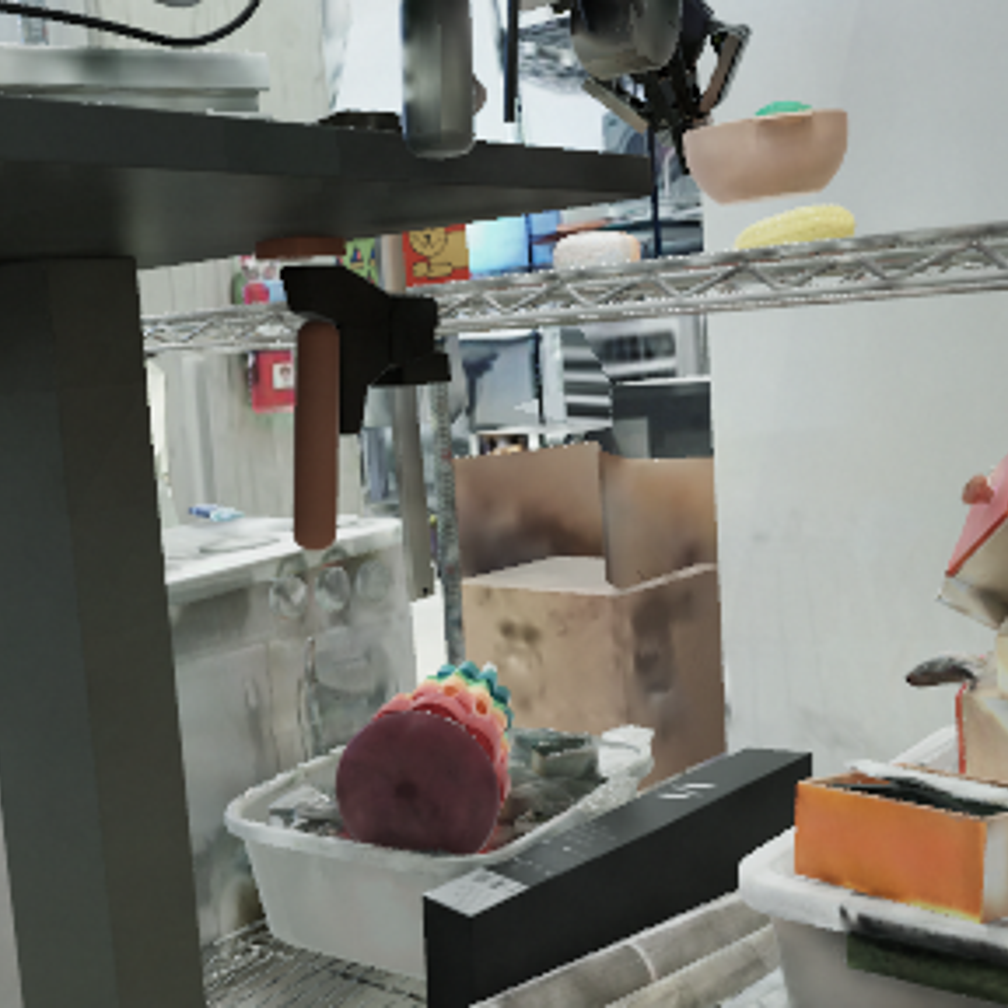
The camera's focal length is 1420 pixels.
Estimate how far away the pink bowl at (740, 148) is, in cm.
99.8
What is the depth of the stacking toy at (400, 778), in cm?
122.2
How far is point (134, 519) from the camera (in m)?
0.695
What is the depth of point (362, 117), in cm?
69.3
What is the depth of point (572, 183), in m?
0.546
